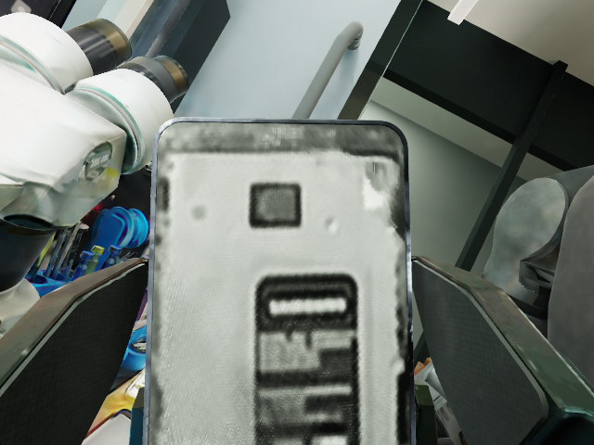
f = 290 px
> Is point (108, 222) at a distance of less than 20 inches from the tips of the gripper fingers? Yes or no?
yes
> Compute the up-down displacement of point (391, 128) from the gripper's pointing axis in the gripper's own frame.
up: 1.5 inches
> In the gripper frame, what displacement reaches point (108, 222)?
left: 9.0 inches; down: 5.0 inches; forward: 9.2 inches
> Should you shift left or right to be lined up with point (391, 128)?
right
